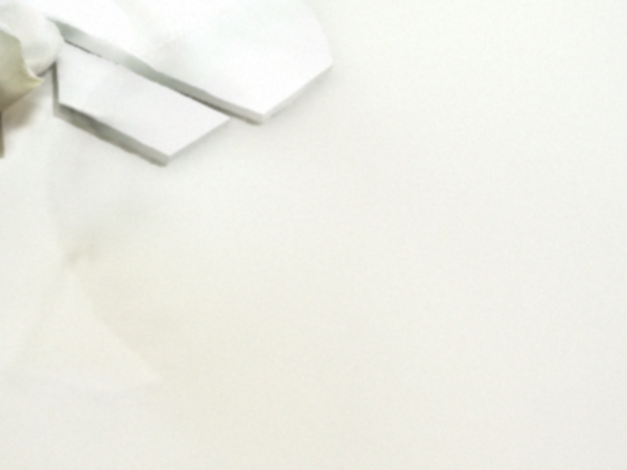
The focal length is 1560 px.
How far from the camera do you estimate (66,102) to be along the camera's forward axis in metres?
0.493

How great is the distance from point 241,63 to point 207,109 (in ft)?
0.091

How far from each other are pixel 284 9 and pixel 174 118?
0.086 meters

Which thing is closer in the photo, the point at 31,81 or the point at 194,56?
the point at 31,81

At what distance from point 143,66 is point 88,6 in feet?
0.102

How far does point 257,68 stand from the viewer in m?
0.530

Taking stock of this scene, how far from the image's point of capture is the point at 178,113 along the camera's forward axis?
503mm

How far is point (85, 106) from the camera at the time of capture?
0.493 meters

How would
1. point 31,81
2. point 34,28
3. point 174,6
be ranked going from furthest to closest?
point 174,6 > point 34,28 > point 31,81

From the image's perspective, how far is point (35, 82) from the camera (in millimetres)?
466

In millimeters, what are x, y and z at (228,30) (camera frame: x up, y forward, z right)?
(71, 538, -29)

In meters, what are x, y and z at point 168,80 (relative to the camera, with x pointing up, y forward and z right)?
(0.051, 0.518, -0.048)

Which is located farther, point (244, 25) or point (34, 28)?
point (244, 25)

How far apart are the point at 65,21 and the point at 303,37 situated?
86 mm

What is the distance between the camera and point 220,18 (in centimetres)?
54.0

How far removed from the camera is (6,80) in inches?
18.39

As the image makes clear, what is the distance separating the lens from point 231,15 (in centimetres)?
54.3
